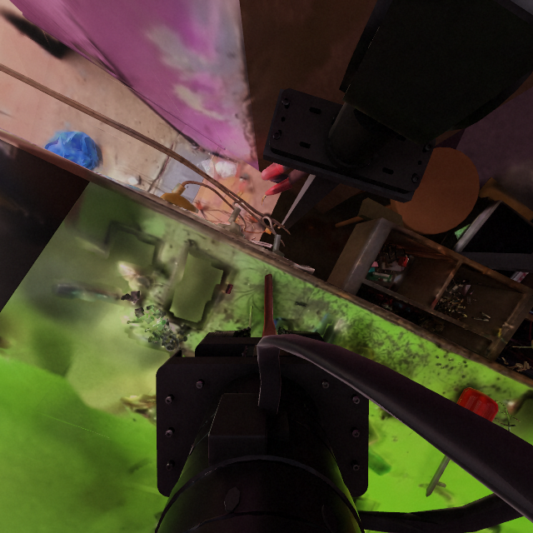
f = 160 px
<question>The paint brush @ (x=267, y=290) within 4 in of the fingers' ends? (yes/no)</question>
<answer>Yes.</answer>
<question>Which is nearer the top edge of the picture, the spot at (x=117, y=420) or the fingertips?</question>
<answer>The fingertips.</answer>
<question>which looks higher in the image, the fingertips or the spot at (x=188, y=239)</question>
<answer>The spot at (x=188, y=239).</answer>
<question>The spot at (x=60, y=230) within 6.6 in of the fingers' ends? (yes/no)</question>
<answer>No.</answer>
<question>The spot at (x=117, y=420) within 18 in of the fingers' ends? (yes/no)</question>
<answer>Yes.</answer>
